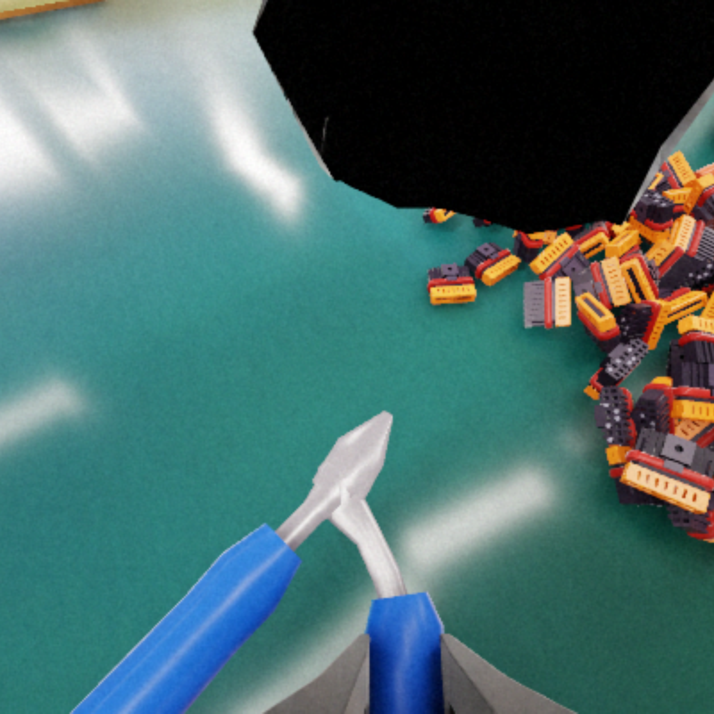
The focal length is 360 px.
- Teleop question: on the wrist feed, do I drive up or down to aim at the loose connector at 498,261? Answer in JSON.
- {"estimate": "up"}
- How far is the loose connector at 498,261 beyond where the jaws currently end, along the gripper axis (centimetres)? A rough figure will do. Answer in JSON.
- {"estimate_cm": 18}
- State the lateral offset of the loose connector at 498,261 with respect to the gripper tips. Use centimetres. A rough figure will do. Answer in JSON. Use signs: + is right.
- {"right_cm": 9}
